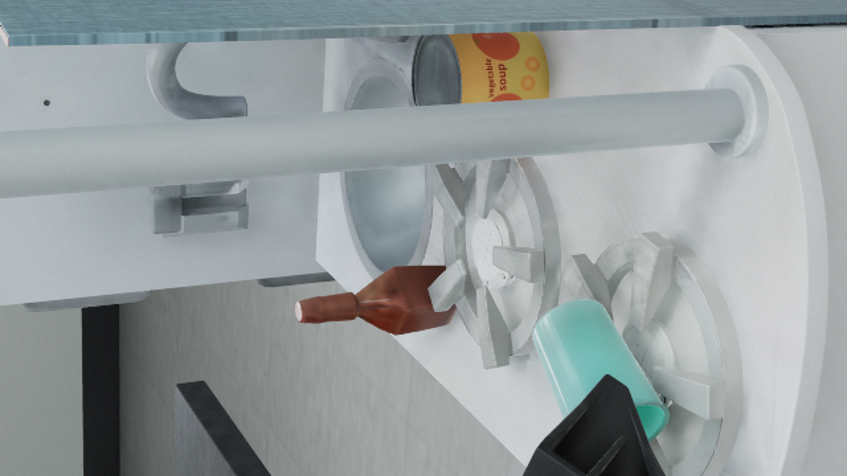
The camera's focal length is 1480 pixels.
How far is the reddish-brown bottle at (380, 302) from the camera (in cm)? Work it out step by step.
Real size ≈ 8.4 cm
Endpoints: (296, 318), (428, 294)
Apparent size = √((428 - 296)² + (318 - 294)²) = 134 px
Distance = focal length × real size / apparent size = 1480 × 8.4 / 134 = 92.8 cm
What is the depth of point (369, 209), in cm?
109.4
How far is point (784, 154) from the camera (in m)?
0.636
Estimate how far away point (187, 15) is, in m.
0.596
